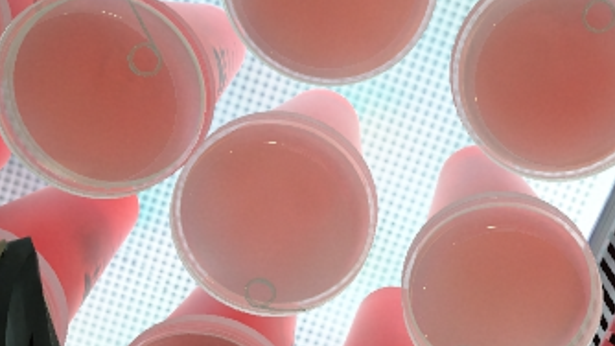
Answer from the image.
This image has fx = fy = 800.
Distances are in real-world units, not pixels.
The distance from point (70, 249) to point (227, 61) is 5 in.
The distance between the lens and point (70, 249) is 17 in.
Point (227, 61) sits 17 in from the camera.
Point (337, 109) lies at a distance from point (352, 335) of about 6 in.
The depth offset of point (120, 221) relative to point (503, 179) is 4 in.
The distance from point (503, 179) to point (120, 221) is 10 in.
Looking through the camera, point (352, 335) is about 20 in away.
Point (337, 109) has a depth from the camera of 18 in.
